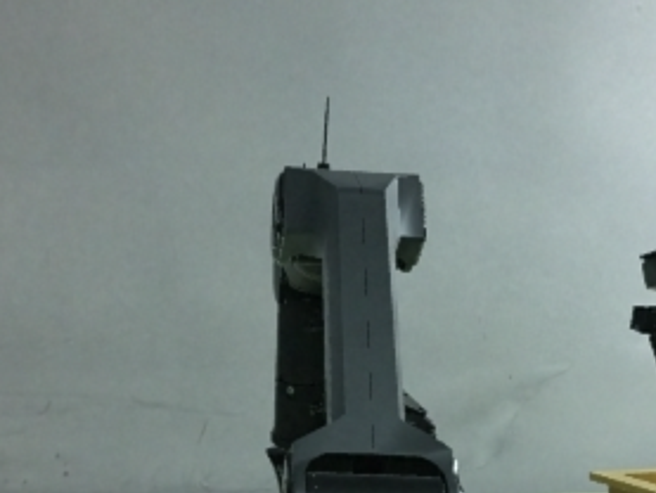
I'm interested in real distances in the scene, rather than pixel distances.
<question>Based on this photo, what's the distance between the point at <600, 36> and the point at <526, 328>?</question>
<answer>0.33m</answer>
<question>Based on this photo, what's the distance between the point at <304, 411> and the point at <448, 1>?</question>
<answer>0.61m</answer>
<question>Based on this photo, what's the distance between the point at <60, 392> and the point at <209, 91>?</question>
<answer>0.33m</answer>
